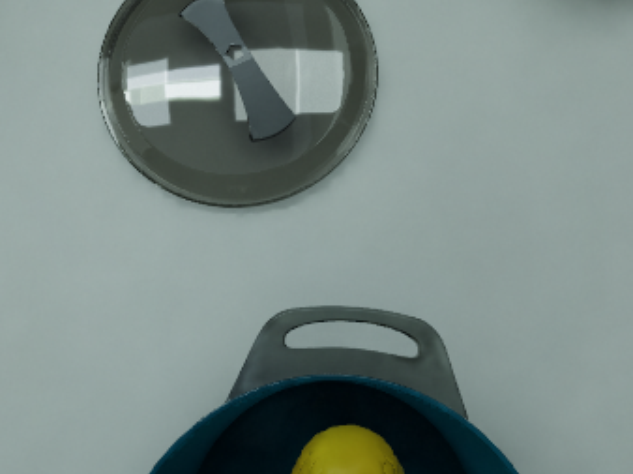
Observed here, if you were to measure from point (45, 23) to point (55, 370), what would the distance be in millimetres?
141

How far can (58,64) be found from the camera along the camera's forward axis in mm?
280

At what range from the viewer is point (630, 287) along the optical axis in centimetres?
26.4

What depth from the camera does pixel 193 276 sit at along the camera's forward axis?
0.265m

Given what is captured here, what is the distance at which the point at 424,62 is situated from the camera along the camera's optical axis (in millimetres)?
279

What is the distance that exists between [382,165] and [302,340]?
0.246 feet

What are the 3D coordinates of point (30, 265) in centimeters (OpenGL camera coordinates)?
(-11.0, -1.1, -26.6)

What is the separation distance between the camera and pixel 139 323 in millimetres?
263

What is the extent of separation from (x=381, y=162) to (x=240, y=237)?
6.3 cm

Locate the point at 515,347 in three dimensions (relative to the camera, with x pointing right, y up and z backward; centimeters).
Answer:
(7.5, -4.1, -26.0)

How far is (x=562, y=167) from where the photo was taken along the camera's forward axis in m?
0.272

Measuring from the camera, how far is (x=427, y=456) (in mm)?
252

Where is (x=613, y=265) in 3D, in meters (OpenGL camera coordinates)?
(0.114, -0.011, -0.265)

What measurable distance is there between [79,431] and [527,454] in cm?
16.3

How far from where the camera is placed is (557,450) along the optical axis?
254mm

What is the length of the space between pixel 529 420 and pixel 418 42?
0.154 metres

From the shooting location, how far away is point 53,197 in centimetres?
27.1
